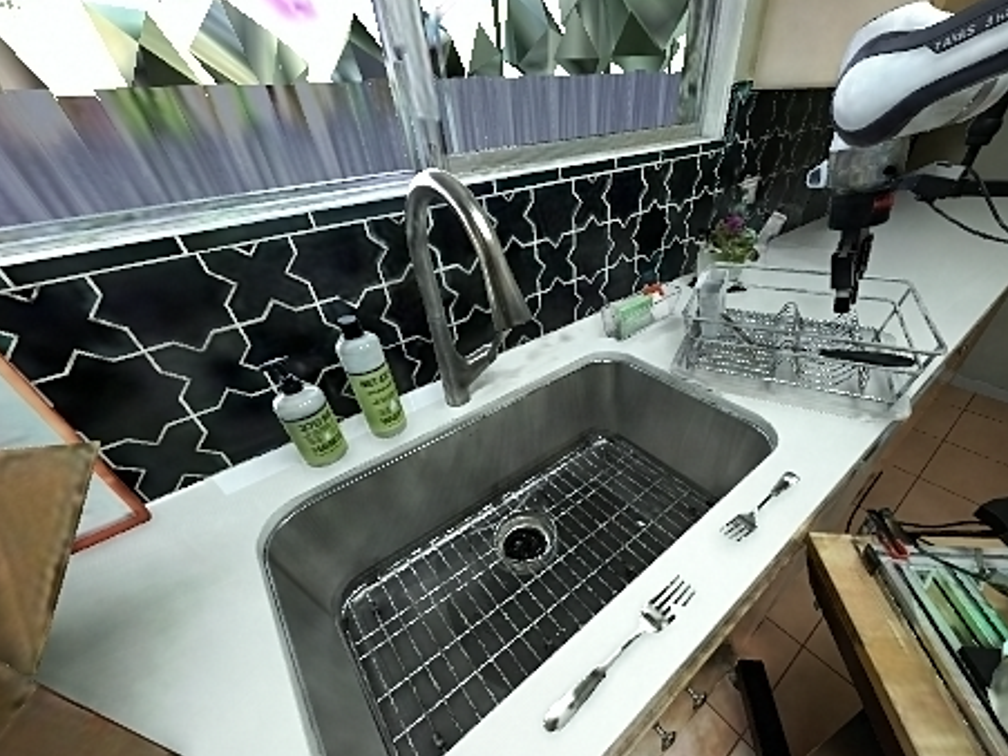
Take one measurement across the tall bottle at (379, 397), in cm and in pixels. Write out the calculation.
Physical size: about 17.6 cm
Edges: (355, 339), (396, 436)
Size in pixels = sqrt((396 - 355)^2 + (436 - 339)^2) = 105 px
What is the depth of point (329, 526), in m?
0.648
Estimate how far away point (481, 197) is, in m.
0.711
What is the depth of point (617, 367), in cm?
90.2
